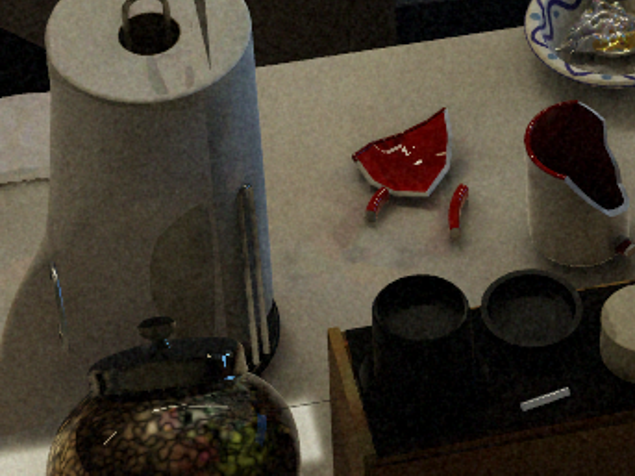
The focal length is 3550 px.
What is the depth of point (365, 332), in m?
2.520
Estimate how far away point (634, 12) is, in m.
3.040
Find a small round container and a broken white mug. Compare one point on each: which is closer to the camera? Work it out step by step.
Small round container: pixel (630, 341), depth ≈ 247.1 cm
Broken white mug: pixel (584, 232), depth ≈ 280.1 cm
Comparison: 247.1 < 280.1
Closer: small round container
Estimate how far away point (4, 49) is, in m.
4.122
